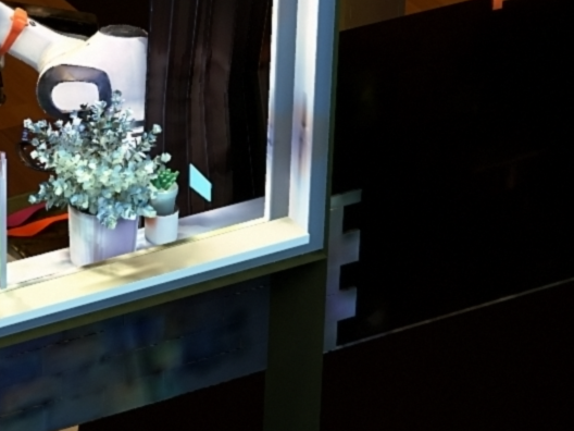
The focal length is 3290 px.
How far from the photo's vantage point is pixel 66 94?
187.55 inches

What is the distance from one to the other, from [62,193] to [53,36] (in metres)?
0.43

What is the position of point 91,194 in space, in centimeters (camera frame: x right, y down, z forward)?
(-26.7, -2.9, 448.6)

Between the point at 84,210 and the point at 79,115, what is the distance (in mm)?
293

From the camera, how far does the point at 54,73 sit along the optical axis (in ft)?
15.64

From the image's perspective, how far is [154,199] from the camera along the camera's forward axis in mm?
4586

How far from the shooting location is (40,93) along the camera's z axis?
477.9 centimetres

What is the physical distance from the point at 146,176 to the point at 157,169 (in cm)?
5.5

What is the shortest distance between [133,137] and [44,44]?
22.4 centimetres

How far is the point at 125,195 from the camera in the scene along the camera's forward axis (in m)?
4.51

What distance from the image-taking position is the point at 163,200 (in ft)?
15.04

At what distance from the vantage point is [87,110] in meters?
4.53

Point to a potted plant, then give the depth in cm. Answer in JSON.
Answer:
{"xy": [115, 194], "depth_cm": 451.1}

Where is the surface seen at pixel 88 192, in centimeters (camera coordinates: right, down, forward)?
(-27.1, -3.2, 449.2)

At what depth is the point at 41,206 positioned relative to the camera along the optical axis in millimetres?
5236
